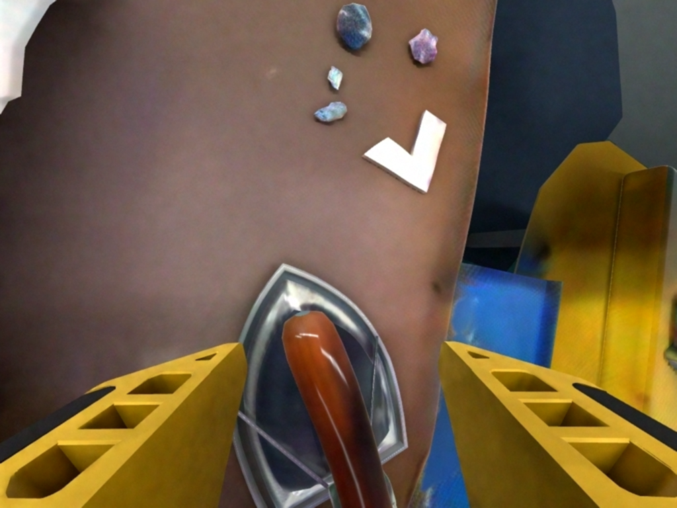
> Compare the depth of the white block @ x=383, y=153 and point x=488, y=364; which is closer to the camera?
Point x=488, y=364 is nearer.
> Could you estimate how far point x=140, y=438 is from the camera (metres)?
Around 0.045 m.
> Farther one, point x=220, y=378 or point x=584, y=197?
It's point x=584, y=197.
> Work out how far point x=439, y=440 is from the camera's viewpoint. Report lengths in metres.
That's 0.268 m.
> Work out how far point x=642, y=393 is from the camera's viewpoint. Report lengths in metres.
That's 0.328 m.
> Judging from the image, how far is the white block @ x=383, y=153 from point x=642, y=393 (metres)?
Roughly 0.452 m in a straight line.
